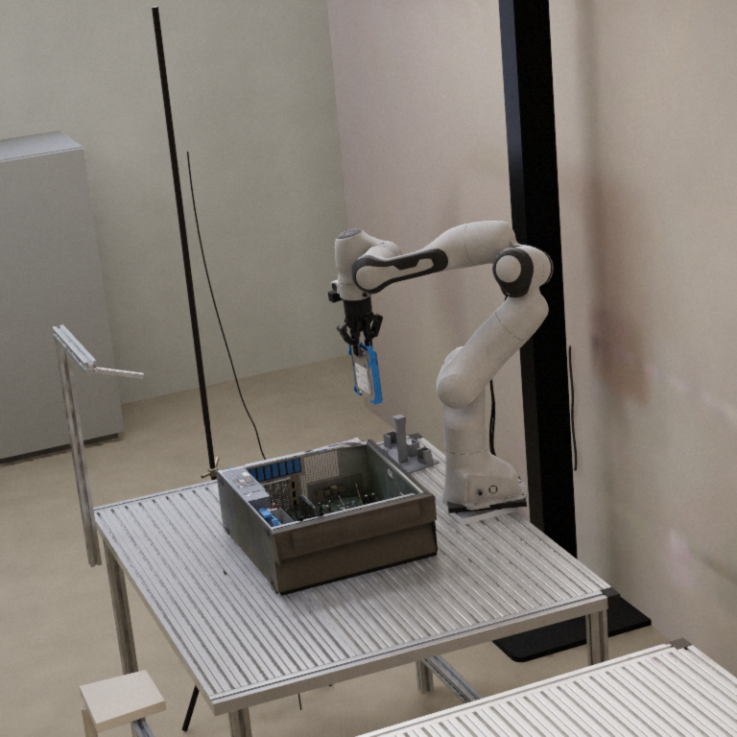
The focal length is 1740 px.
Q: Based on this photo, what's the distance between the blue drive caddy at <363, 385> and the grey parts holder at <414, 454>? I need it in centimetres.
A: 31 cm
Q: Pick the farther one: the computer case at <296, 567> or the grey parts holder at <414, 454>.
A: the grey parts holder
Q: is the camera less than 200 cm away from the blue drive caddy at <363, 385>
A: nope
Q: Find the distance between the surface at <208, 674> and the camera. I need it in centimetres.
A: 384 cm
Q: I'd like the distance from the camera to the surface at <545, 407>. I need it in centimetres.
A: 544 cm
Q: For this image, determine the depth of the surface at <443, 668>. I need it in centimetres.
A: 510 cm
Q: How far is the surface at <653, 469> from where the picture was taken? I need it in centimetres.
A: 534 cm
